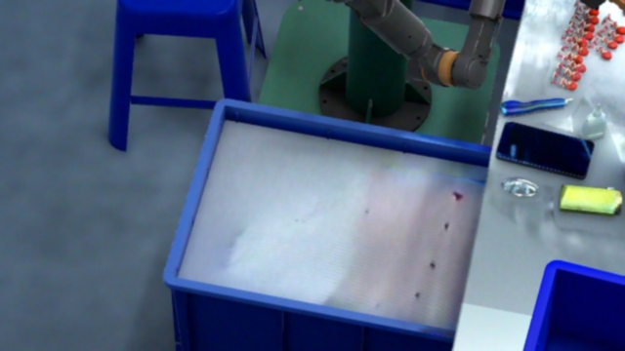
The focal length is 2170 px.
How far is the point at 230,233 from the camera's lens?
4232mm

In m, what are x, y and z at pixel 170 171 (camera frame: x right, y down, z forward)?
(-0.326, -0.010, 4.975)

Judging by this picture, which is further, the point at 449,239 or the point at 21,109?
the point at 21,109

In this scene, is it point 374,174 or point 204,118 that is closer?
point 374,174

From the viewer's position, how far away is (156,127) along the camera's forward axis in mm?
5047

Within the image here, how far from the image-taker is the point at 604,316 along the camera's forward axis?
3589mm

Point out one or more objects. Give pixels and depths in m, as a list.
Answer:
- yellow sponge [573, 195]: 4.018 m
- blue crate [245, 329]: 4.219 m
- blue stool [229, 49]: 4.733 m
- dark rectangular slab [563, 156]: 4.071 m

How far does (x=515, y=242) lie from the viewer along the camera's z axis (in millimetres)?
3971

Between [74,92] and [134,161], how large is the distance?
0.820 feet

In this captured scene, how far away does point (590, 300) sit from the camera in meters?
3.567

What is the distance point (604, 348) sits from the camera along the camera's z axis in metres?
3.640

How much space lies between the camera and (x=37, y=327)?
4728 mm

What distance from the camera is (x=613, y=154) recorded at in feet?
13.417

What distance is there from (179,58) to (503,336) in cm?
157.5

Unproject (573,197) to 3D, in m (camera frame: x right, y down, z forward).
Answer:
(0.484, 0.041, 4.016)

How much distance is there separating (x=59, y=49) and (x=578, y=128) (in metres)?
1.547

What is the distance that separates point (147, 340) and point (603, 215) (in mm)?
1174

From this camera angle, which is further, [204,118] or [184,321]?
[204,118]
